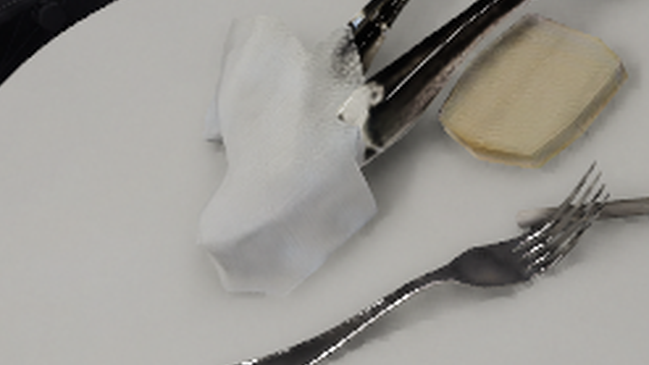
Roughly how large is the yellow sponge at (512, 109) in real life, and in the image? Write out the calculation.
Actual span: about 7.3 cm
Endpoints: (470, 152), (588, 34)
Apparent span = sqrt((588 - 470)^2 + (152 - 34)^2) = 167 px
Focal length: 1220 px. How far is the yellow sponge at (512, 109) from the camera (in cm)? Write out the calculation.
Depth = focal length * actual span / apparent span = 1220 * 7.3 / 167 = 53.3 cm
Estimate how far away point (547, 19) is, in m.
0.54
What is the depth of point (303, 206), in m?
0.51
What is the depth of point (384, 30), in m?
0.60
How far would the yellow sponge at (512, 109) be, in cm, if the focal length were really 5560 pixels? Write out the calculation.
Depth = focal length * actual span / apparent span = 5560 * 7.3 / 167 = 243.0 cm
